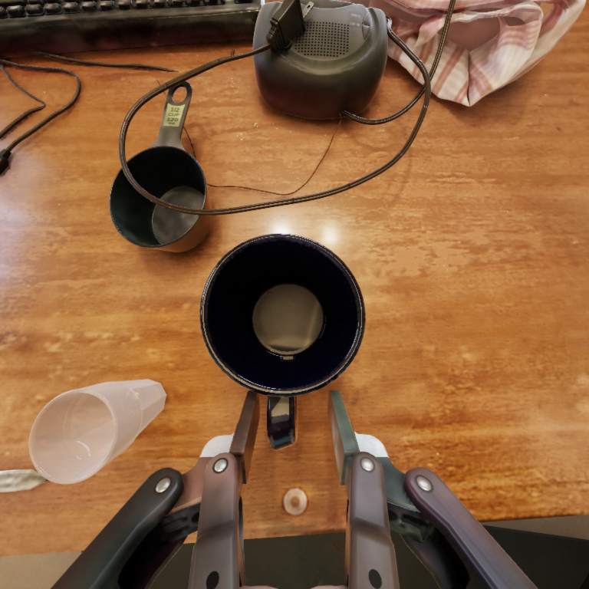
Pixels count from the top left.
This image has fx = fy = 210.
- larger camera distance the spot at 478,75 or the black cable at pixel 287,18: the spot at 478,75
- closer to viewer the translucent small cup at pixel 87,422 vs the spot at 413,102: the translucent small cup at pixel 87,422
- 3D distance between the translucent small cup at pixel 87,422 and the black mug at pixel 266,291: 162 mm
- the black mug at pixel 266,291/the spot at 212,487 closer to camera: the spot at 212,487
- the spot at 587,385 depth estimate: 189 mm
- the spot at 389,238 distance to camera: 211 mm
